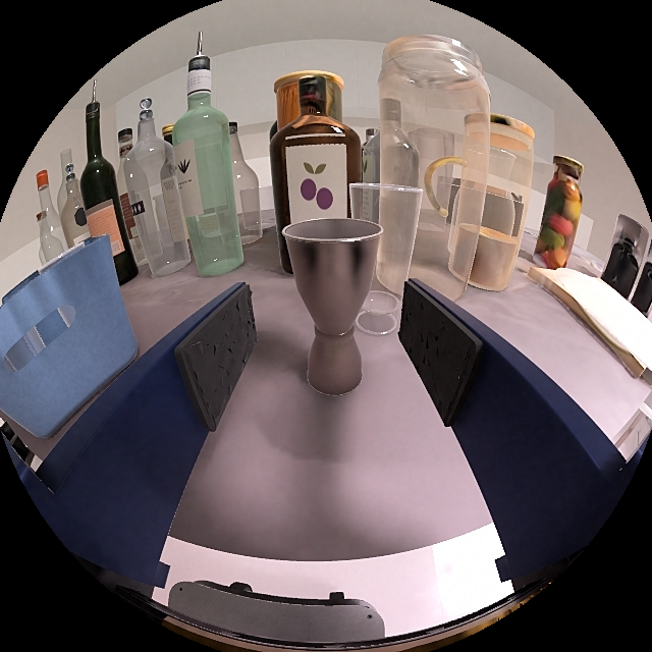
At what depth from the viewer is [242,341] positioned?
0.078 metres

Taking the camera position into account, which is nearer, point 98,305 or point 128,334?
point 98,305

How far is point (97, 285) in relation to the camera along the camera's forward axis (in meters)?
0.101

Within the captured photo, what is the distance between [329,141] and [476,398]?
227 millimetres

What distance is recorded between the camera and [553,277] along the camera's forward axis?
245mm

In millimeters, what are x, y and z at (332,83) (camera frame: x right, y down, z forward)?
(9, -322, 193)

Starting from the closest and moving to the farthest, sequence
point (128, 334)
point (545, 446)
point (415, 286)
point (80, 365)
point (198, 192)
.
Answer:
point (545, 446), point (415, 286), point (80, 365), point (128, 334), point (198, 192)

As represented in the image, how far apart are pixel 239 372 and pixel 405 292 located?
6.6cm

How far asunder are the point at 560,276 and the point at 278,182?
1.459ft

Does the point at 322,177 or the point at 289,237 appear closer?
the point at 289,237

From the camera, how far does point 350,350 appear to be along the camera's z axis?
12.3 centimetres

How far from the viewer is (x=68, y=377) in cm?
9.2

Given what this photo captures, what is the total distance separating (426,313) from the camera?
0.216ft

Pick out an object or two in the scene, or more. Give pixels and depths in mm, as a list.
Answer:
- green glass bottle (201, 180): 207 mm
- steel jigger (335, 252): 79 mm
- blue plastic tray (66, 383): 90 mm
- green wine bottle (107, 214): 229 mm
- clear liquor bottle (166, 213): 259 mm
- wooden board (555, 287): 226 mm

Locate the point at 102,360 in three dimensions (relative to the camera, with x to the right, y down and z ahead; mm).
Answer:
(-168, 26, 119)

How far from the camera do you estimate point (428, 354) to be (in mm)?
65

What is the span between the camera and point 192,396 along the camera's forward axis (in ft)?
0.150
